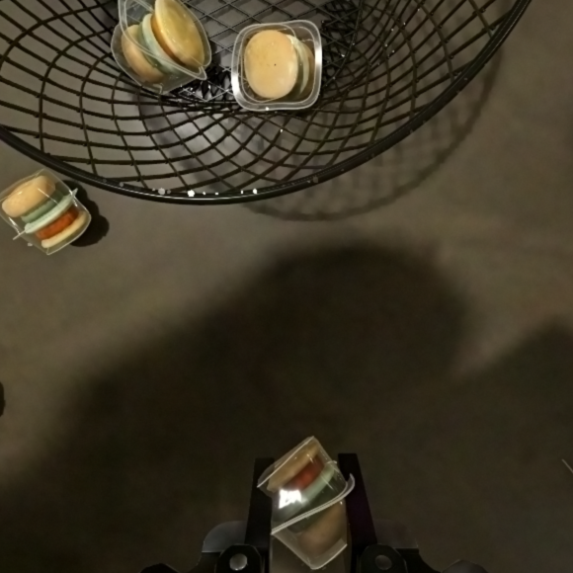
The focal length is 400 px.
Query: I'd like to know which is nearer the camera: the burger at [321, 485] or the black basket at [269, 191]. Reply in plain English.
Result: The black basket is closer to the camera.
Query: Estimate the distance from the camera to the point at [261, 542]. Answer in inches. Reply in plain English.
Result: The depth is 4.4 inches.
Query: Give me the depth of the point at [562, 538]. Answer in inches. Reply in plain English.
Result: The depth is 10.7 inches.
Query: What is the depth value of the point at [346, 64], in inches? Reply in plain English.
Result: Roughly 7.2 inches.
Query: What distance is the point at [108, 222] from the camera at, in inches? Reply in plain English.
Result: I'd say 8.4 inches.
